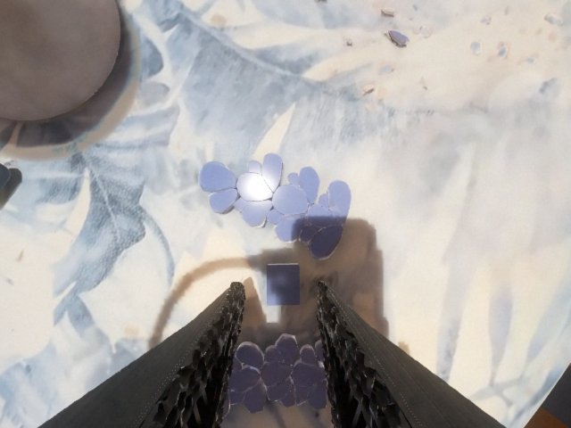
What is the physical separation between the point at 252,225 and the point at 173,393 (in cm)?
7.1

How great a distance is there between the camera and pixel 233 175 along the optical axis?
4.04 inches

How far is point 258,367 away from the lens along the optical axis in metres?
0.100

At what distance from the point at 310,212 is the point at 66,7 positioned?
0.468ft

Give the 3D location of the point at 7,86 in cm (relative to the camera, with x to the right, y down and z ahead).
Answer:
(-12.4, -5.7, 8.3)

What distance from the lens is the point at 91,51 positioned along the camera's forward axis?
9.4 cm

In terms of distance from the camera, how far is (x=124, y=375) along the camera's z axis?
39mm

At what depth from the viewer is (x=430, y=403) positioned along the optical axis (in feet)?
0.114

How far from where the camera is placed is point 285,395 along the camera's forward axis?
0.100 metres

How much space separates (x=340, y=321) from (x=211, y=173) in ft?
0.302

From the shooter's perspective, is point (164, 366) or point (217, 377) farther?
point (217, 377)

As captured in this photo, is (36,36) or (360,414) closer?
(360,414)

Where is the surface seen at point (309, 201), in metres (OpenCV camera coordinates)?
(0.013, -0.007, 0.102)

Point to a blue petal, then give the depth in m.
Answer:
[332, 237], 0.102 m

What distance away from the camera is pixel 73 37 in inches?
3.41

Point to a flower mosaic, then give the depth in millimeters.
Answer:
(270,376), 100 millimeters

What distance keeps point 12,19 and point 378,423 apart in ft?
0.562

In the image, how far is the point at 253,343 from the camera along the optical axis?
104 millimetres

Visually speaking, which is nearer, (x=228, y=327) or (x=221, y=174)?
(x=228, y=327)
